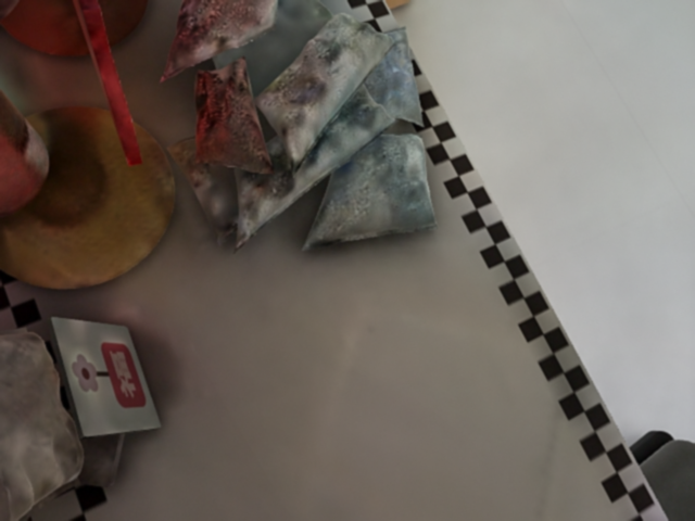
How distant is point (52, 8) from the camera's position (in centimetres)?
35.7

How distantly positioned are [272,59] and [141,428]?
235 mm

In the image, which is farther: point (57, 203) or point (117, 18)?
point (117, 18)

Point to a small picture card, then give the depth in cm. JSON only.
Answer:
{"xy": [98, 354], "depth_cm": 28.8}

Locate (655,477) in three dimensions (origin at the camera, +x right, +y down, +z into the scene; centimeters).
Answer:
(61.5, 43.2, 106.8)

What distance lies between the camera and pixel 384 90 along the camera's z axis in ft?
1.188

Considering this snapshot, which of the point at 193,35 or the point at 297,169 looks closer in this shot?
the point at 297,169

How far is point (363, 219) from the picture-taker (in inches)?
13.08

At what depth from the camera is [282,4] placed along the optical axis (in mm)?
351

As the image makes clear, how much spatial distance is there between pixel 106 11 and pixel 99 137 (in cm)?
9.4

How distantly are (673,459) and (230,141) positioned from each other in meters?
1.169

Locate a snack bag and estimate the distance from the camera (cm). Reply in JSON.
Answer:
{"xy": [375, 180], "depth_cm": 33.9}

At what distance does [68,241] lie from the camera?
0.319 metres

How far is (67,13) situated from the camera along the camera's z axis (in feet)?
1.172

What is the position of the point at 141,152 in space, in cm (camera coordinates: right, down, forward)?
(-13.1, -6.9, 34.0)

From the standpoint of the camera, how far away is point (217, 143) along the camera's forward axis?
0.299 metres

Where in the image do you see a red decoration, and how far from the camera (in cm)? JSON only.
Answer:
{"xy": [104, 55], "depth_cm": 27.3}

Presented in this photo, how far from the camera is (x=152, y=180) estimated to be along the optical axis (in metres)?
0.336

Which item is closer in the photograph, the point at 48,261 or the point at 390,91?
the point at 48,261

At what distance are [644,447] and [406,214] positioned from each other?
1120mm
